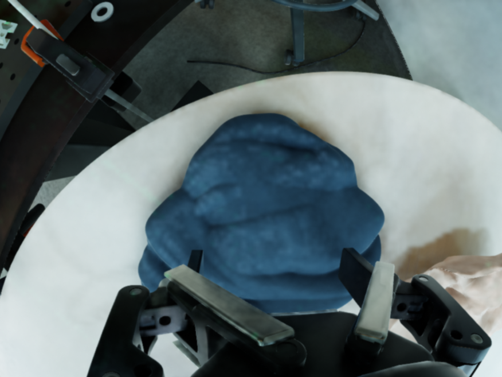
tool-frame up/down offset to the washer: up: 18.2 centimeters
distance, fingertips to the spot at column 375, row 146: 11.8 centimeters
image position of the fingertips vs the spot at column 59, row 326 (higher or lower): higher
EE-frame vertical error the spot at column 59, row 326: down: 8.5 centimeters
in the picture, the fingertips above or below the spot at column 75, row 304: above
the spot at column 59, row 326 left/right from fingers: left: 18.7 centimeters
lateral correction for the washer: left: 13.4 centimeters
